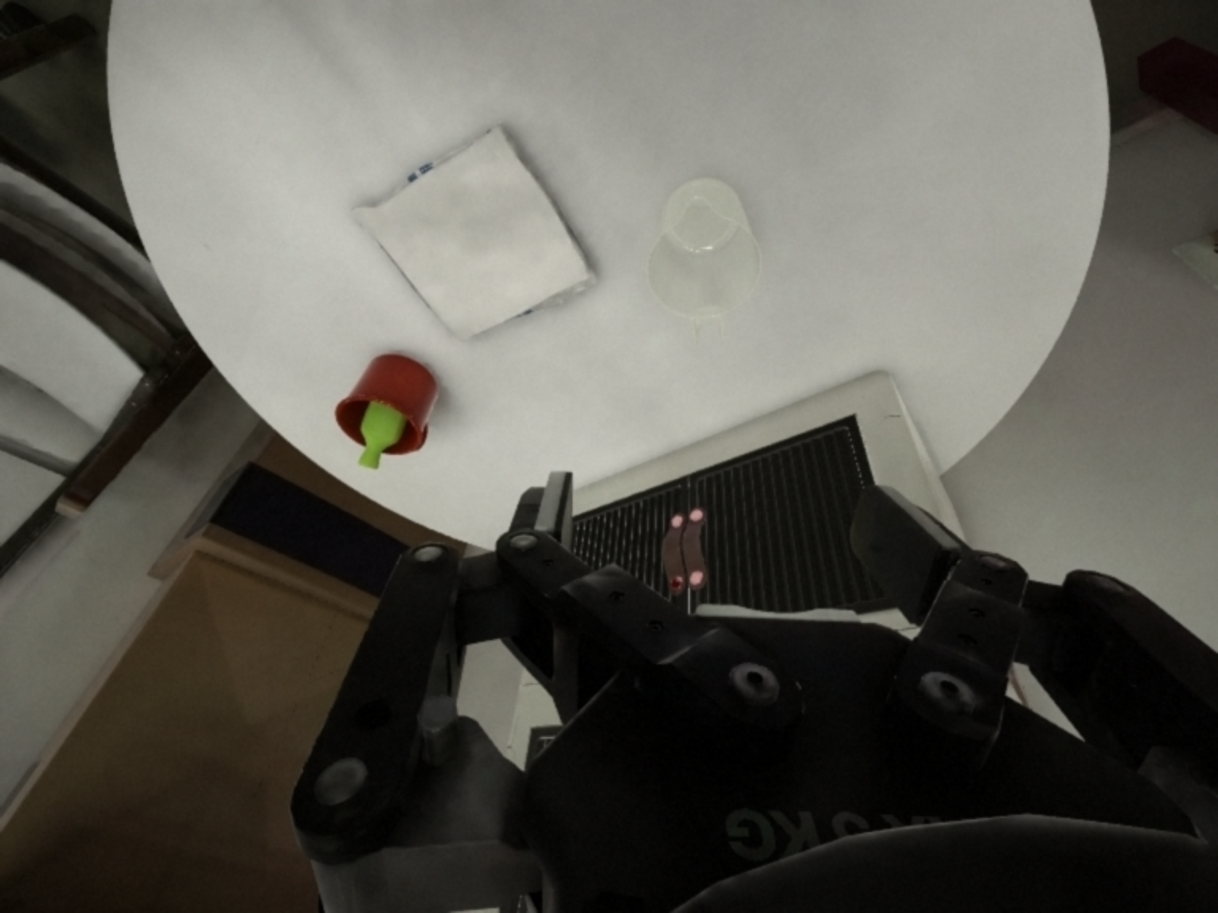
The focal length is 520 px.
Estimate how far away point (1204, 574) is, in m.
0.55
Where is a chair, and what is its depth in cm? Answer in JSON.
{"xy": [49, 354], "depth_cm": 93.8}
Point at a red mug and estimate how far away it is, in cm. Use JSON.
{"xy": [384, 374], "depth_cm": 55.5}
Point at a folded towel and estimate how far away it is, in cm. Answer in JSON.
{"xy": [520, 240], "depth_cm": 44.6}
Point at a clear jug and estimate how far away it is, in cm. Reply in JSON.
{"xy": [708, 235], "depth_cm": 44.5}
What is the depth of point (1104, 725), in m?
0.10
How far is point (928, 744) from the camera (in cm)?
6.6
